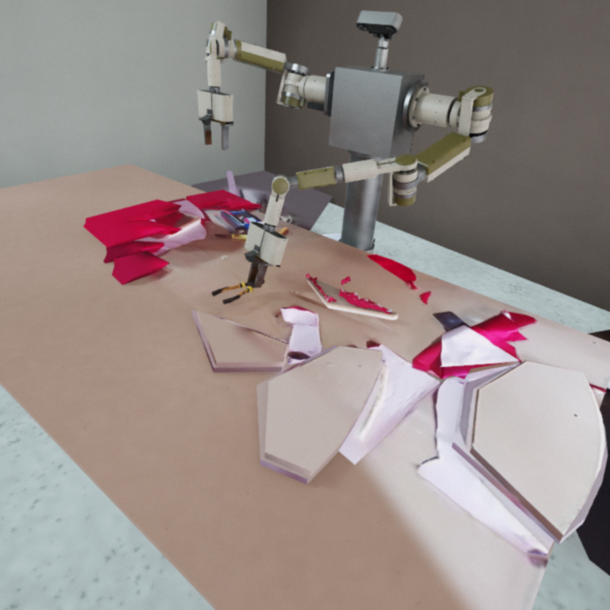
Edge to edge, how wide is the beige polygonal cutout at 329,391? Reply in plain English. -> The width of the beige polygonal cutout at 329,391 is about 8.7 inches.
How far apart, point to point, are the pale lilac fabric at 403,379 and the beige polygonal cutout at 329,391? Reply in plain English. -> Measured in 3D, the distance from the pale lilac fabric at 403,379 to the beige polygonal cutout at 329,391 is 8.5 inches.
